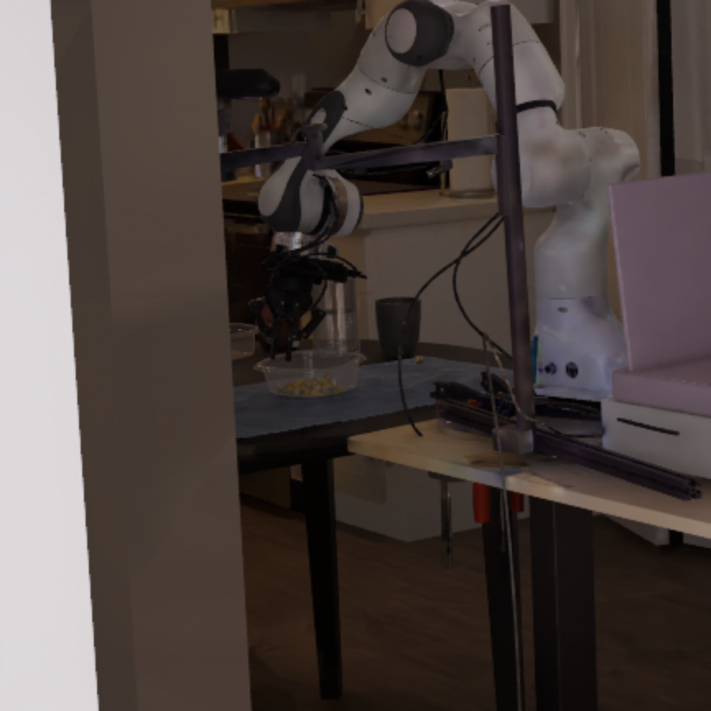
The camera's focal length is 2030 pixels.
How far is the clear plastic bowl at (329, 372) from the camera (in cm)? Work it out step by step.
Real size ≈ 15.8 cm
Edges: (265, 374), (357, 374)
Apparent size = 357 − 265 = 92 px
Depth = focal length × real size / apparent size = 2030 × 15.8 / 92 = 348.6 cm
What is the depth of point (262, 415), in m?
3.32
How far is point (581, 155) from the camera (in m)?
3.01
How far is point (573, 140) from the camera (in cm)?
301.1
